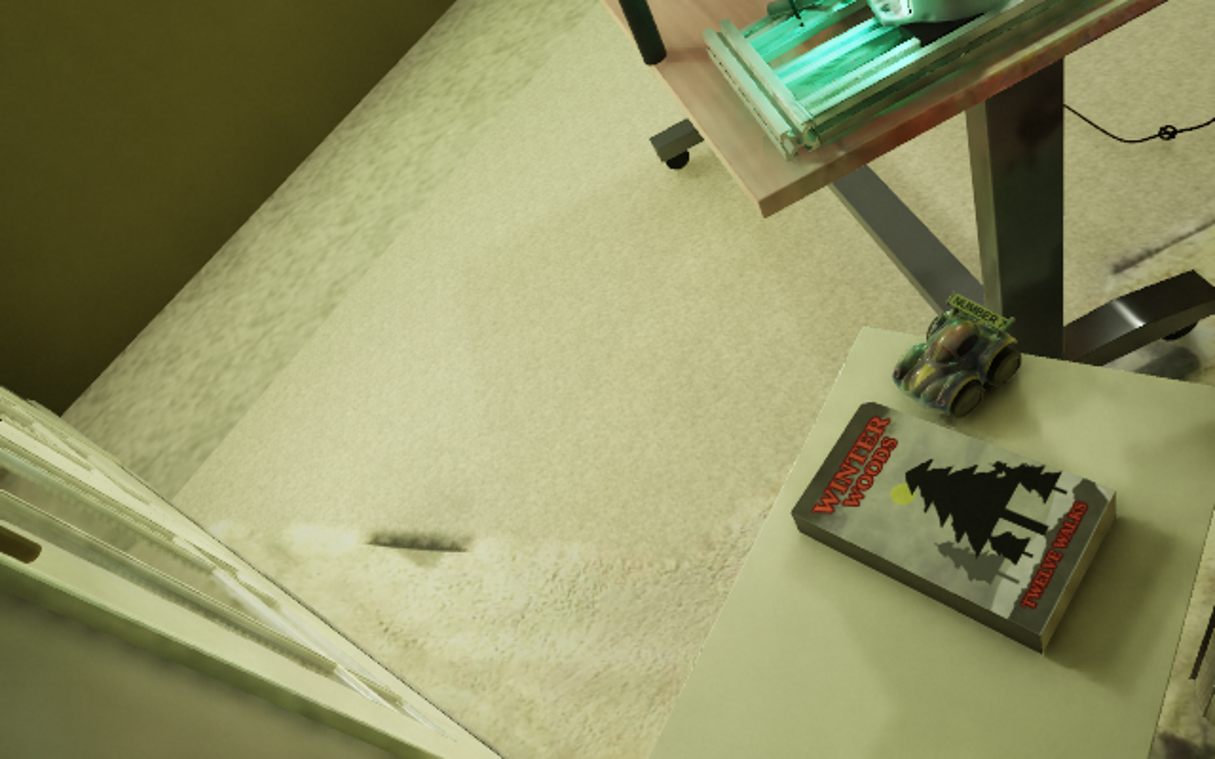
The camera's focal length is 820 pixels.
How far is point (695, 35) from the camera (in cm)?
111.4
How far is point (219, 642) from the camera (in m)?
0.756
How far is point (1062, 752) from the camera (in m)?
0.460
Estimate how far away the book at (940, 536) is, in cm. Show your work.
Actual size ≈ 10.9 cm
Edge pixels: (914, 590), (988, 444)
Size in pixels = √((988 − 914)² + (590 − 444)²) = 164 px
Depth = focal length × actual size / size in pixels = 820 × 10.9 / 164 = 54.5 cm
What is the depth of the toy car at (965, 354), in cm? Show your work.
Actual size ≈ 8.4 cm
Edge pixels: (921, 407), (999, 315)
Size in pixels = √((999 − 921)² + (407 − 315)²) = 121 px
Depth = focal length × actual size / size in pixels = 820 × 8.4 / 121 = 56.9 cm
